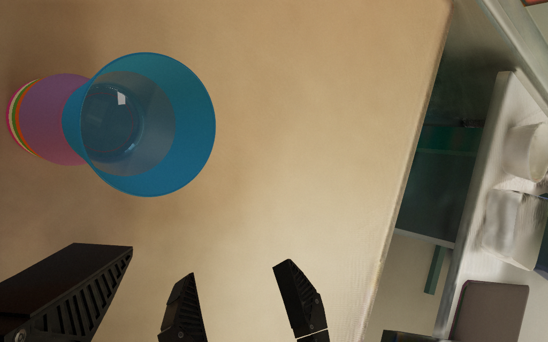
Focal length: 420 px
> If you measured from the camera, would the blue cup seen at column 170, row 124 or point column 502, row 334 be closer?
the blue cup seen at column 170, row 124
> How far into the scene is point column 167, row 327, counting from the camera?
333 mm
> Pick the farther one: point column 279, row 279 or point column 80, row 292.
point column 279, row 279
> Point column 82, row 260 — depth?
162 mm
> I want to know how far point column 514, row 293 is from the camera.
1175 mm
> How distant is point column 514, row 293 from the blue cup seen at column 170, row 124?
1231 mm
